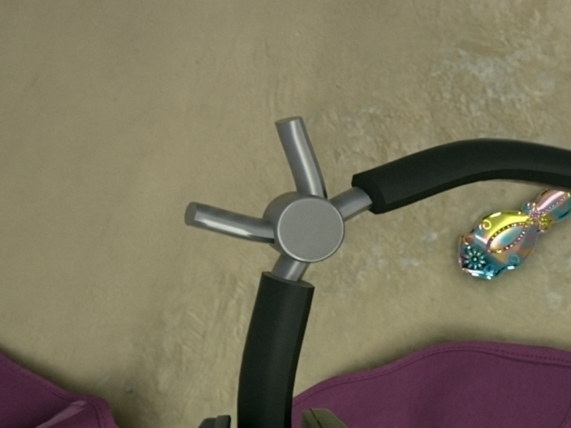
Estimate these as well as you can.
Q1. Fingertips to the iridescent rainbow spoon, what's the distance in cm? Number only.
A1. 16.9

